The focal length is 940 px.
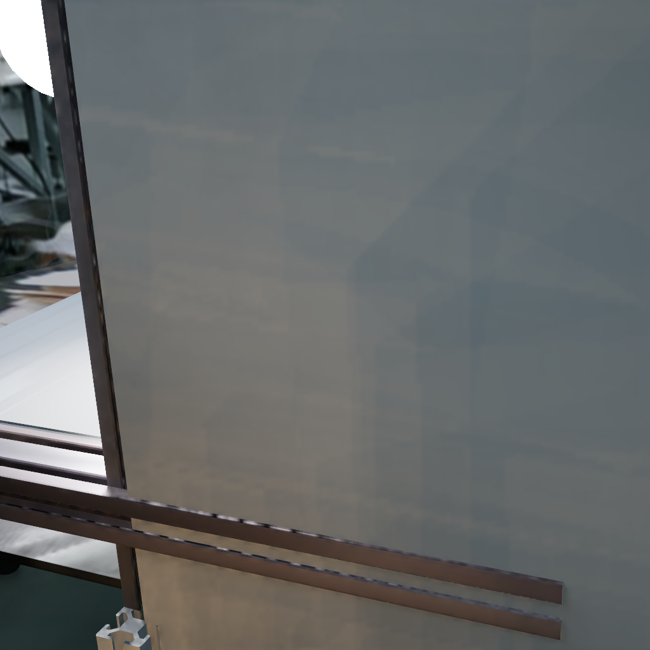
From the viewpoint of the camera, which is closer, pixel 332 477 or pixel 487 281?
pixel 487 281

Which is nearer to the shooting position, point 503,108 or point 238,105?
point 503,108

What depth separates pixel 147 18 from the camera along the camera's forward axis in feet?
1.342

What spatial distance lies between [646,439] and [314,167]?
0.580 ft

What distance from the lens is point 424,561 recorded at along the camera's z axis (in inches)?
17.19

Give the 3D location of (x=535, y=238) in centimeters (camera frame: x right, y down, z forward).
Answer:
(8.3, -3.4, 37.0)

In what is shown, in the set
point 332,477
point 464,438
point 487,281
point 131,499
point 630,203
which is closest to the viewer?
point 630,203

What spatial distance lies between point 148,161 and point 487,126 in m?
0.160

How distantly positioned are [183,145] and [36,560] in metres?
0.317

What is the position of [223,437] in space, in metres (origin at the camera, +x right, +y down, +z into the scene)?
(-0.051, 0.056, 0.465)

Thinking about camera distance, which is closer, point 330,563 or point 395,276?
point 395,276

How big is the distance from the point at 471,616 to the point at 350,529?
69 mm

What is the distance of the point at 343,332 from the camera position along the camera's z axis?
41.9 cm

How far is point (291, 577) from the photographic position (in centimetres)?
47.2

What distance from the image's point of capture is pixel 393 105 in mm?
376

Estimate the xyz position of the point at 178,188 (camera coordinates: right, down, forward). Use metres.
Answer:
(-0.067, -0.062, 0.430)

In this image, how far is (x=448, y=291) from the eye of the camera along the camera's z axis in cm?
39.2

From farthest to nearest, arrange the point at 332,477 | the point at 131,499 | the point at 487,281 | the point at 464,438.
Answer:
the point at 131,499
the point at 332,477
the point at 464,438
the point at 487,281

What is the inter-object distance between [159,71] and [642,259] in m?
0.221

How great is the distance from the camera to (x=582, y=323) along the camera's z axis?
1.224 feet

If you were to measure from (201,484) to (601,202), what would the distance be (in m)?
0.246

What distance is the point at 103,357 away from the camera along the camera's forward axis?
0.491 meters

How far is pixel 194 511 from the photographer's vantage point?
487 millimetres
